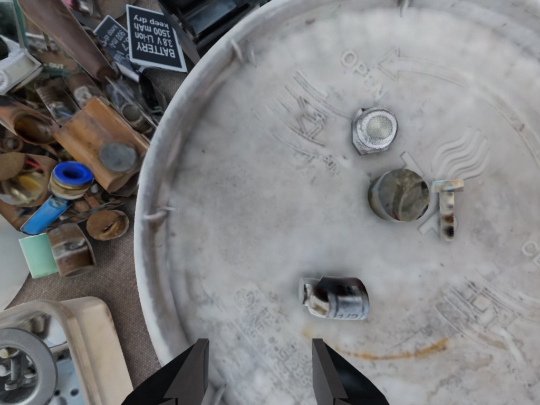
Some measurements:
Question: In end-effector terms, how much left/right and up/down until the tool tip points at the brown pipe fitting at (75, 249)?
Answer: 15.8cm to the left, 5.8cm up

Question: Tell me the sideways offset of the orange-brown block at (84, 140) relative to the end effector.
Answer: 14.0cm to the left

Question: Say the move that gets the fingers lined up with the plastic box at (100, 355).
Answer: 12.8cm to the left, 2.3cm down

Question: In this camera frame, is the orange-brown block at (84, 140) above or below where the gripper is pointing, i.e. should it move up or down?
Answer: up

Question: quick check: the fitting at (66, 186) left or right of the tool tip
Answer: left

Question: Looking at this frame, should the TCP go left to align with the round cap at (394, 200)?
Answer: nope

Question: What forward advance puts the fingertips level with the fitting at (66, 186)?
Answer: 1.1cm

